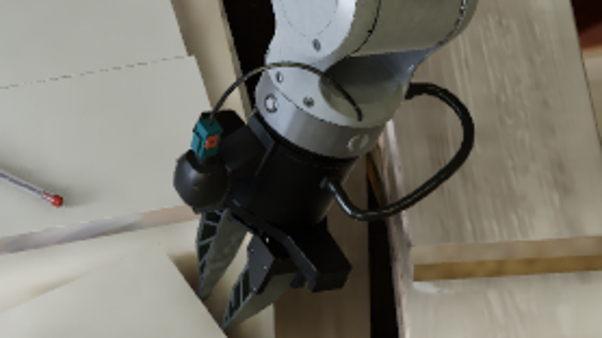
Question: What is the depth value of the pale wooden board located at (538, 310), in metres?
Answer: 1.59

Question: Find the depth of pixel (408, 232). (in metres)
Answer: 1.58

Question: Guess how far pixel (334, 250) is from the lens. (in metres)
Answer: 1.53

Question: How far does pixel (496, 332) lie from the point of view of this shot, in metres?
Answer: 1.57

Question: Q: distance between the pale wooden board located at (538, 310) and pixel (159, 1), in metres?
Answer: 0.36

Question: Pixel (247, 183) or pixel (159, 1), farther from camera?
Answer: pixel (159, 1)

